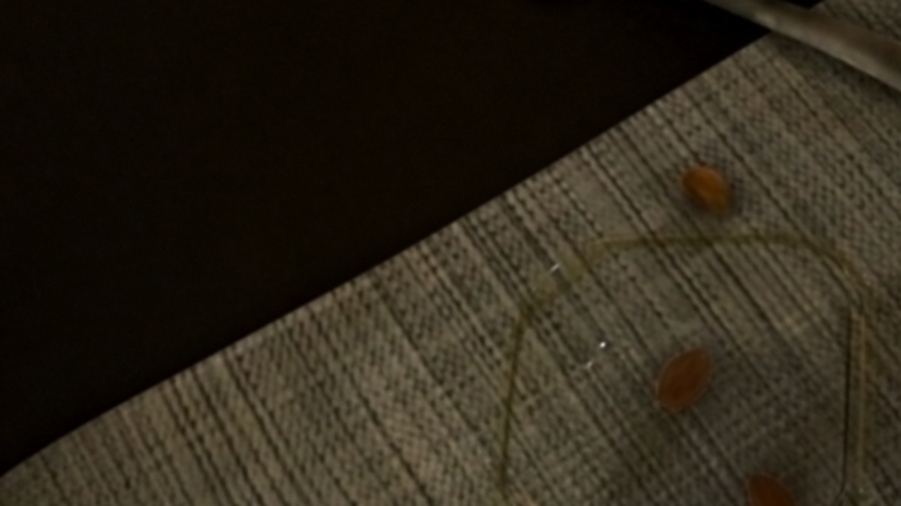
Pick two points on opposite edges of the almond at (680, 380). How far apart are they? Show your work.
True size ≈ 1.7 cm
Endpoints: (660, 402), (709, 352)
Apparent size = √((709 - 660)² + (402 - 352)²) = 70 px
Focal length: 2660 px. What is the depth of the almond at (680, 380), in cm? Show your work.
Distance from the camera = focal length × true size / apparent size = 2660 × 1.7 / 70 = 64.6 cm
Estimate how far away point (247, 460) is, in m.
0.672
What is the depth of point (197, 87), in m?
0.744
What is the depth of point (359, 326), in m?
0.686
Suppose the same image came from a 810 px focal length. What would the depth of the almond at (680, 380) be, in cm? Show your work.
Distance from the camera = focal length × true size / apparent size = 810 × 1.7 / 70 = 19.7 cm
